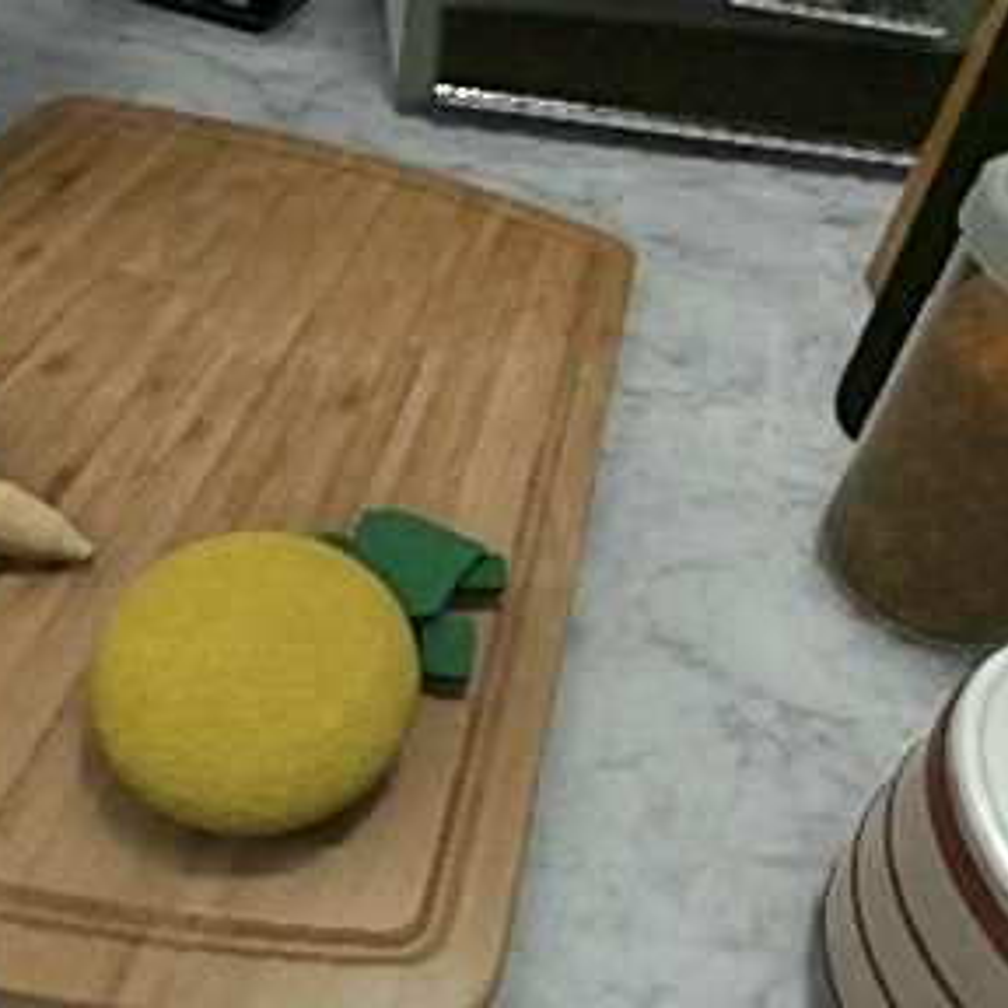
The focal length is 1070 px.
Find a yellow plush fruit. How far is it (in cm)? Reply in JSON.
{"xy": [288, 656], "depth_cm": 25.9}
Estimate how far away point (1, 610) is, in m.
0.303
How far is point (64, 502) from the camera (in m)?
0.337
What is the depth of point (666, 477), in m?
0.422
